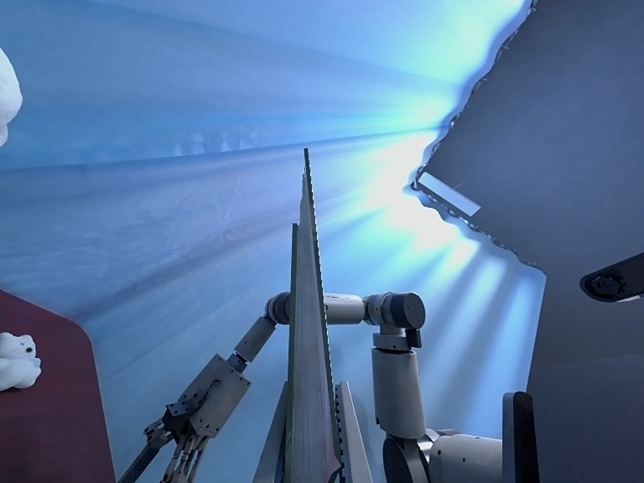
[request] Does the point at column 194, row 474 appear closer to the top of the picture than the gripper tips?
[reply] No.
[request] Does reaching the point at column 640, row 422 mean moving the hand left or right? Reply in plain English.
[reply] My answer: right.
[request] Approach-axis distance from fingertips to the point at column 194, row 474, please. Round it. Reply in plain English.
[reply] Approximately 13cm.
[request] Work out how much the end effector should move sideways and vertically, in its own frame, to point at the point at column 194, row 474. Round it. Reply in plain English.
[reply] Shift 17cm left and 24cm down.
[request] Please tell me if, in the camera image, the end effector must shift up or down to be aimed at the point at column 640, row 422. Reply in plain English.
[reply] Nudge it down.
